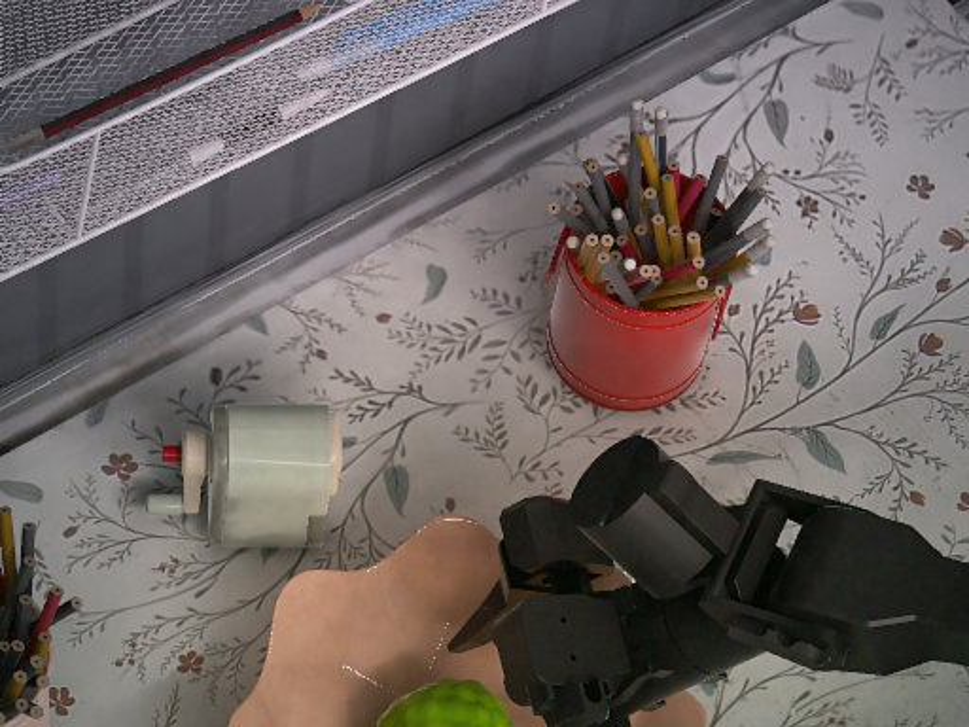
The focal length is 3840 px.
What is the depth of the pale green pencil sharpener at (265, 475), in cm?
207.7
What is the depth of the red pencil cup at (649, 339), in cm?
222.8
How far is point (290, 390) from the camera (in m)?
2.188
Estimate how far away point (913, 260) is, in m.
2.271
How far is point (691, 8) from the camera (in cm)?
235.5
